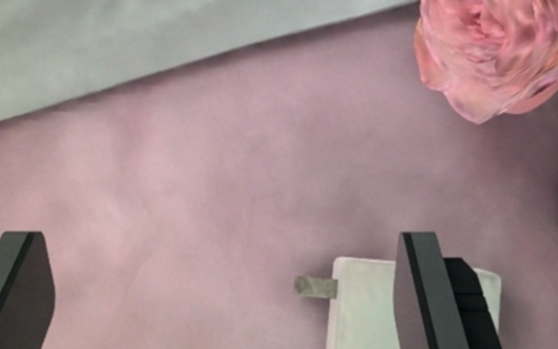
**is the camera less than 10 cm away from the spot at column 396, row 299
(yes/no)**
no

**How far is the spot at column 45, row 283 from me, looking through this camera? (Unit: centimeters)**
It's about 16.0 cm away.

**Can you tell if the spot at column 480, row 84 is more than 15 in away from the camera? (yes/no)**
no

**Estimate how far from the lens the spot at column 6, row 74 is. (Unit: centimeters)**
Approximately 27.4 cm.

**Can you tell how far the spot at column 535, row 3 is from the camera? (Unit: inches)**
8.2 in or so.

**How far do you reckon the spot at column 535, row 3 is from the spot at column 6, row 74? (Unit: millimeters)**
About 179 mm apart.

